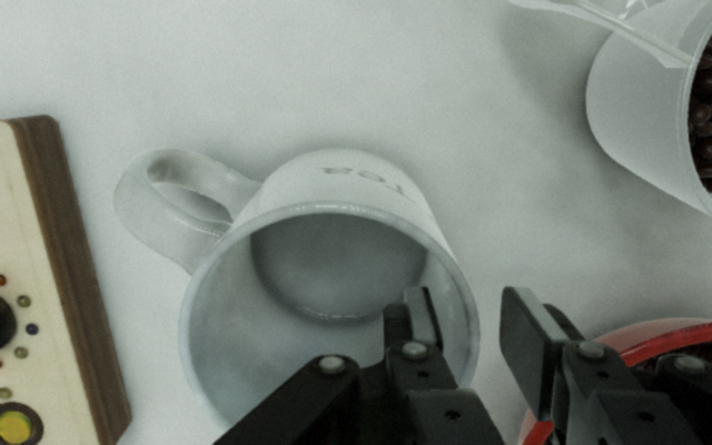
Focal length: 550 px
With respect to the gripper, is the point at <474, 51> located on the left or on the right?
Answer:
right
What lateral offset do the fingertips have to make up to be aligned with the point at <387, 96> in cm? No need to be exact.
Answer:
2 left
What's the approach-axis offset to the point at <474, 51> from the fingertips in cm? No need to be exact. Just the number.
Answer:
8
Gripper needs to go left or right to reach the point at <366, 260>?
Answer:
left
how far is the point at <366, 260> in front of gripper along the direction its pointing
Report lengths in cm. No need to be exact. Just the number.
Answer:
7
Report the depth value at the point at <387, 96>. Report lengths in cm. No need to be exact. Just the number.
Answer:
23
